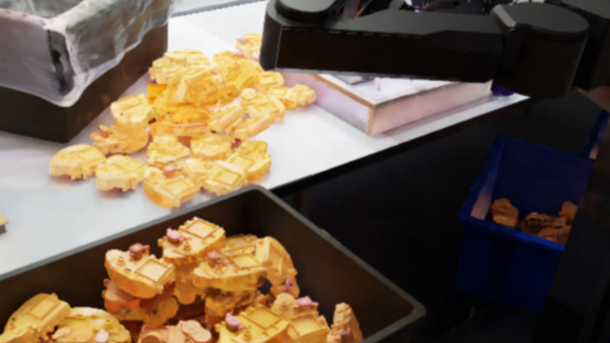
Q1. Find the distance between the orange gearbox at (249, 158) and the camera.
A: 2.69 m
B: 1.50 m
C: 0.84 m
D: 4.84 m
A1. B

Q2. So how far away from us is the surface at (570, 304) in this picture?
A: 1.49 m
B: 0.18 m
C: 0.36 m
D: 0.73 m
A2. A

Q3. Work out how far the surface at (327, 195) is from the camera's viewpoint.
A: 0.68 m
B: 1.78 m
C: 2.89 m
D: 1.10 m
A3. C

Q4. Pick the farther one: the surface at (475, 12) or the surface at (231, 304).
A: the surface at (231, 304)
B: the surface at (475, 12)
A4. B

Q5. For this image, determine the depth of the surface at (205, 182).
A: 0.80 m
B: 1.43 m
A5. B

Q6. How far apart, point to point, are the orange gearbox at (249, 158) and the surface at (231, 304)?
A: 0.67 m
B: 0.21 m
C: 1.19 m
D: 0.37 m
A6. D

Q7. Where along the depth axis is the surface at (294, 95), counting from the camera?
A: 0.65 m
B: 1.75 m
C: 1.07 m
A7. B

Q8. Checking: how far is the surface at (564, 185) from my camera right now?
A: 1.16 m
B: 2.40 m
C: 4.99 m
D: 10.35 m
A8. B

